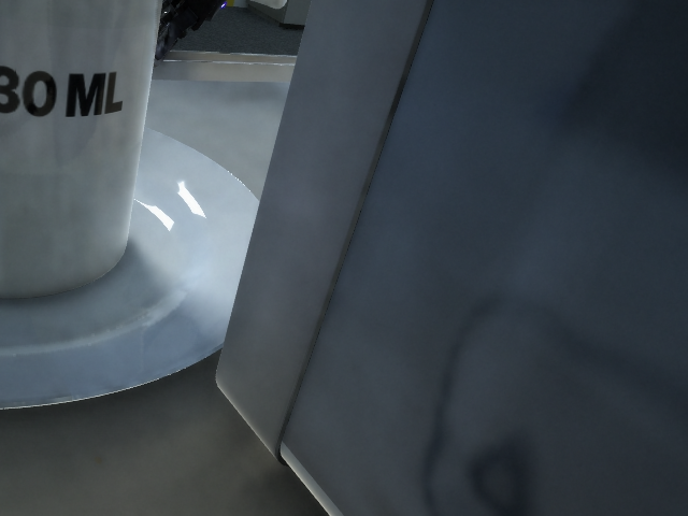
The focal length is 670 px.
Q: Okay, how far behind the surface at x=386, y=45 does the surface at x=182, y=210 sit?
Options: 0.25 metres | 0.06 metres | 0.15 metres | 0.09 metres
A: 0.15 metres
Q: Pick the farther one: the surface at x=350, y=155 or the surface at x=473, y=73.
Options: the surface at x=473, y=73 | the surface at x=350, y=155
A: the surface at x=350, y=155
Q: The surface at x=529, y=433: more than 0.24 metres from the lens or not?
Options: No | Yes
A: No
